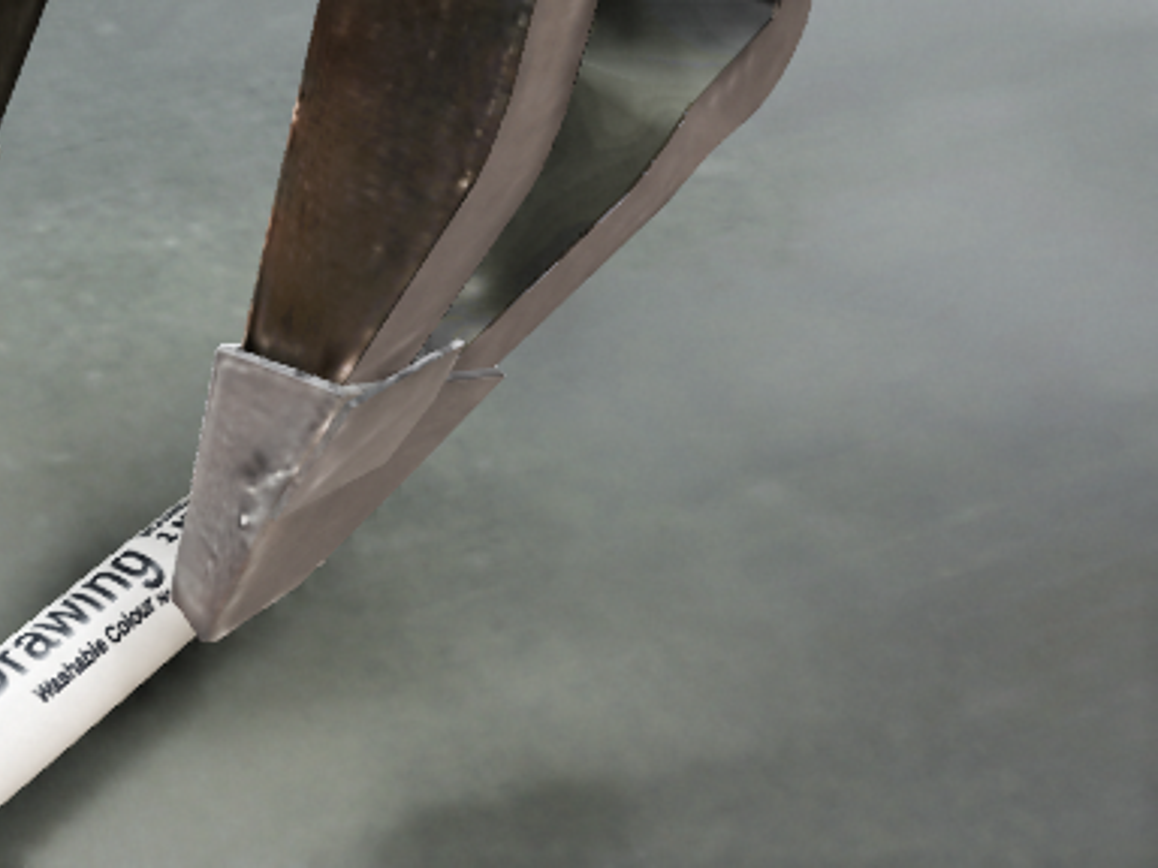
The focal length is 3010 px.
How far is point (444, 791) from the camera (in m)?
0.306
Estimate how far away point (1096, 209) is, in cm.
39.6
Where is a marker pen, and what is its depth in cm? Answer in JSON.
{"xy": [10, 739], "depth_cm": 29.4}
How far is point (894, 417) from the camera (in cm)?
35.9
